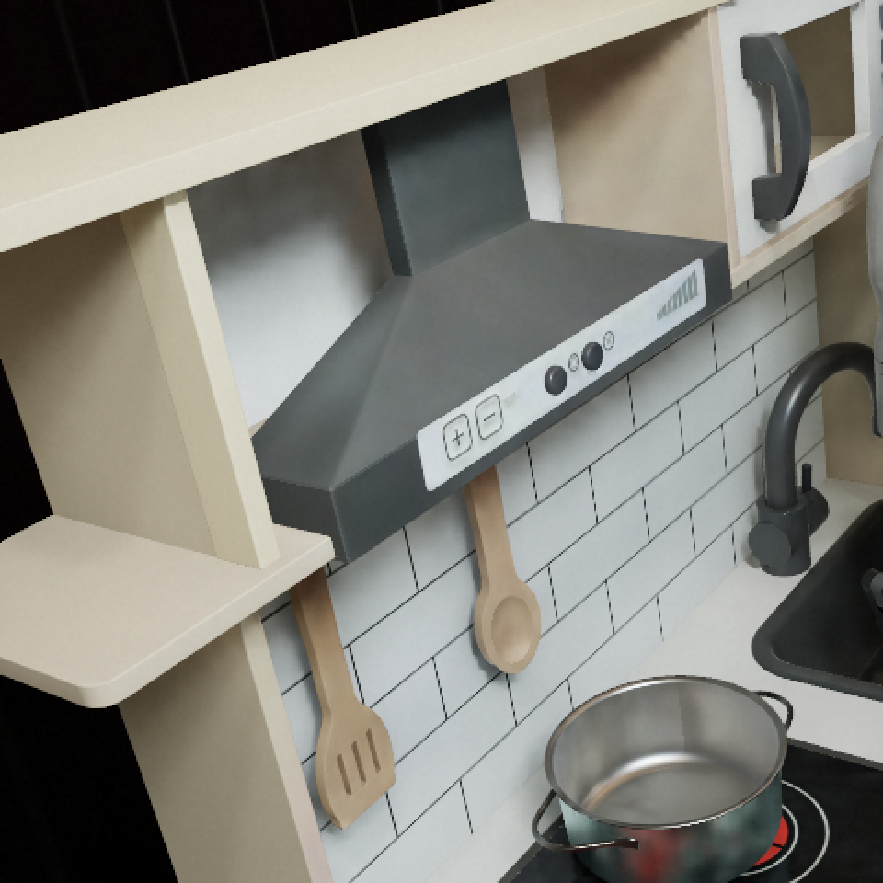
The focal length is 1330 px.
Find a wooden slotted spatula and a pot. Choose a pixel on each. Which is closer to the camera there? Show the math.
Wooden slotted spatula: pixel (354, 727), depth ≈ 58.1 cm
Pot: pixel (646, 812), depth ≈ 68.9 cm
Compare the depths: 58.1 < 68.9
Answer: wooden slotted spatula
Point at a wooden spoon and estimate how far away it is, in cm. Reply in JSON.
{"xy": [499, 595], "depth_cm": 65.7}
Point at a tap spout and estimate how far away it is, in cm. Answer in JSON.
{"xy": [793, 403], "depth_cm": 86.0}
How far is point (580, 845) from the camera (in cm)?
61.4
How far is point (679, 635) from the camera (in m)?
0.846
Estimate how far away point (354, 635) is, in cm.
60.8
